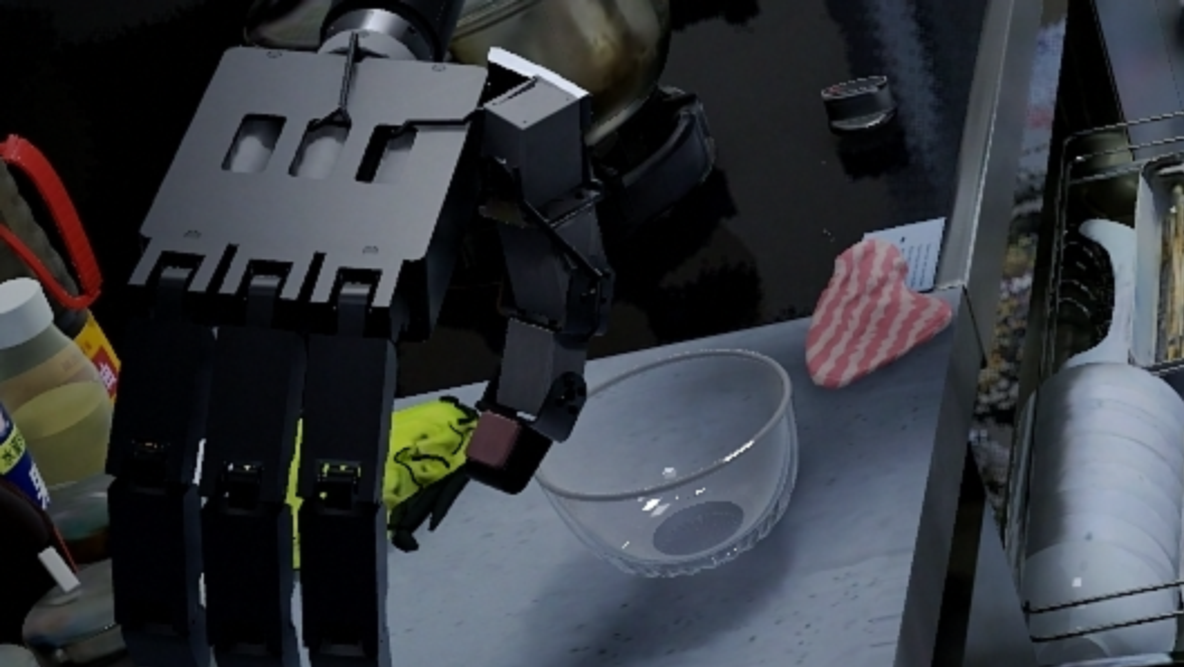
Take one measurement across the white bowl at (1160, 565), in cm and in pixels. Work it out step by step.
True span ≈ 8.8 cm
Edges: (1031, 531), (1166, 553)
Span in the image = √((1166 - 1031)² + (553 - 531)²) = 137 px
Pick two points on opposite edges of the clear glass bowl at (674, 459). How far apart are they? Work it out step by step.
True span ≈ 12.0 cm
Edges: (553, 507), (796, 426)
Span in the image = √((796 - 553)² + (507 - 426)²) = 256 px
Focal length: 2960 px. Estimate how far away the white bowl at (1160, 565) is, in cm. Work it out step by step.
Distance = focal length × true span / span in the image = 2960 × 8.8 / 137 = 190.1 cm
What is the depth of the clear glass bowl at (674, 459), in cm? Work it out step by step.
Distance = focal length × true span / span in the image = 2960 × 12.0 / 256 = 138.8 cm
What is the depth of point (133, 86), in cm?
181.1
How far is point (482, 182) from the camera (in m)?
1.143
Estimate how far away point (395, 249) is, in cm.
107.1
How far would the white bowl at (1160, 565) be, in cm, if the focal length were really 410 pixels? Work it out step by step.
Distance = focal length × true span / span in the image = 410 × 8.8 / 137 = 26.3 cm
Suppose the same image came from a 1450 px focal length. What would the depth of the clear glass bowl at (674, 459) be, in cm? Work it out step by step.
Distance = focal length × true span / span in the image = 1450 × 12.0 / 256 = 68.0 cm
